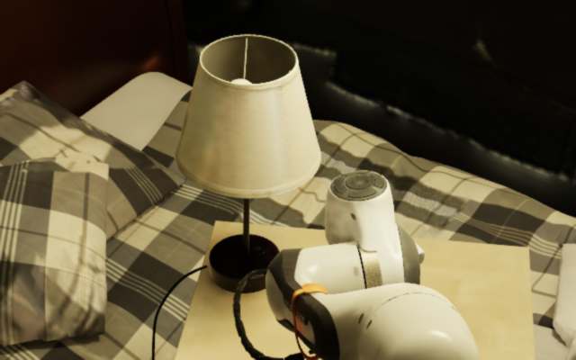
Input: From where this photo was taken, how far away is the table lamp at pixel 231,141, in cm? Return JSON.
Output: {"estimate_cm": 169}
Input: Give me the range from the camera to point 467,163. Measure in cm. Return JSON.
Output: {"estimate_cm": 345}
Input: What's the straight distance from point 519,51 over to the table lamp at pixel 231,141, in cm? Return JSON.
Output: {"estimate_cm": 192}
